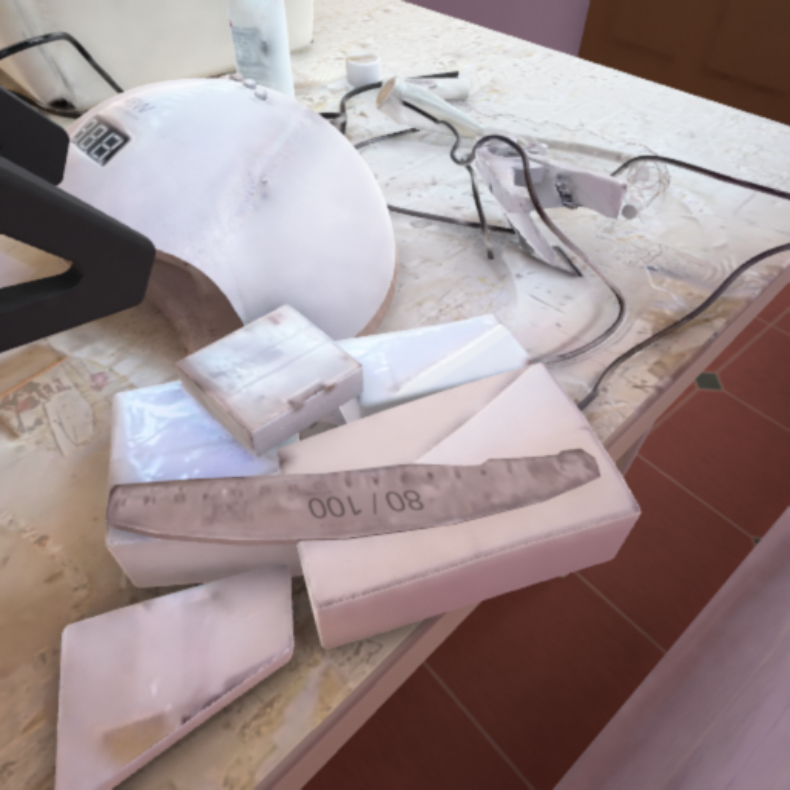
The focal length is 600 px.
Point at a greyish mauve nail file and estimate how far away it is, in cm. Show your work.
Location: (292, 520)
Opposite edges: (106, 521), (581, 485)
Apparent size = √((581 - 106)² + (521 - 485)²) = 476 px
Real size ≈ 16.1 cm
Distance from the camera = focal length · real size / apparent size = 600 · 16.1 / 476 = 20.3 cm
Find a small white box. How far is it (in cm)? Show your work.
Location: (272, 357)
Opposite edges: (209, 414), (331, 339)
Apparent size = √((331 - 209)² + (414 - 339)²) = 143 px
Real size ≈ 5.5 cm
Distance from the camera = focal length · real size / apparent size = 600 · 5.5 / 143 = 23.1 cm
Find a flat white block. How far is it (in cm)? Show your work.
Location: (193, 665)
Opposite edges: (58, 715), (292, 646)
Apparent size = √((292 - 58)² + (715 - 646)²) = 244 px
Real size ≈ 7.2 cm
Distance from the camera = focal length · real size / apparent size = 600 · 7.2 / 244 = 17.7 cm
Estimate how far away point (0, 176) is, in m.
0.09
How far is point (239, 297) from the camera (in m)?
0.26
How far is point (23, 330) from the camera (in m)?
0.11
